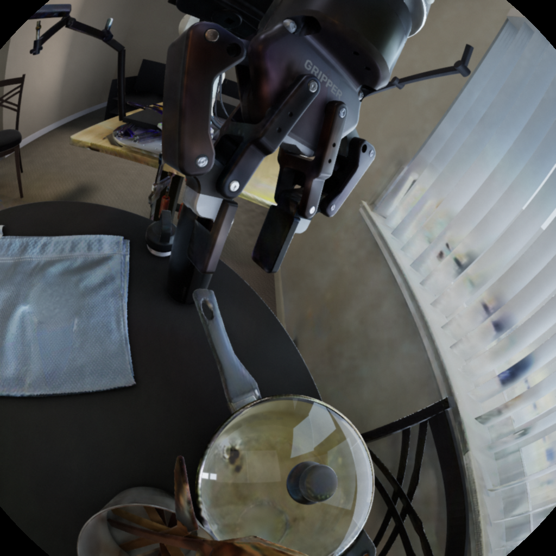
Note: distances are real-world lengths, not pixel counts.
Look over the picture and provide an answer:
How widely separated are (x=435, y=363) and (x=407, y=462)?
0.950 feet

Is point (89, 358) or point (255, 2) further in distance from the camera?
point (89, 358)

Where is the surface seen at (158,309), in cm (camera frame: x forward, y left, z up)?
(41.5, 21.9, -5.7)

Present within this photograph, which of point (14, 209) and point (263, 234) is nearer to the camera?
point (263, 234)

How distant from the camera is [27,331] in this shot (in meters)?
0.25

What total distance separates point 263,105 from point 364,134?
4.365 ft

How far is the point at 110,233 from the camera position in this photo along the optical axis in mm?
465

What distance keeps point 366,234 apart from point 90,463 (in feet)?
3.48

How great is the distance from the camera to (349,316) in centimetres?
92.4

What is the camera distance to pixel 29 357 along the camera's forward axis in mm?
228

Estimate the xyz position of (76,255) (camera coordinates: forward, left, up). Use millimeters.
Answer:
(380, 404, 45)

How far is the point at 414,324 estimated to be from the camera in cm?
63.6

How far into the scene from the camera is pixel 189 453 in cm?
28.0

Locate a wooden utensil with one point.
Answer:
[189,521]

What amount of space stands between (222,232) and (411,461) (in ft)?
2.41

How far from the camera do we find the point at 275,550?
89 millimetres

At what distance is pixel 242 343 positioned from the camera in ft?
1.48

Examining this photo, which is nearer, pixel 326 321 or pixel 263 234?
pixel 263 234

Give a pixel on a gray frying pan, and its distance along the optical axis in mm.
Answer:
(248, 392), 328 mm
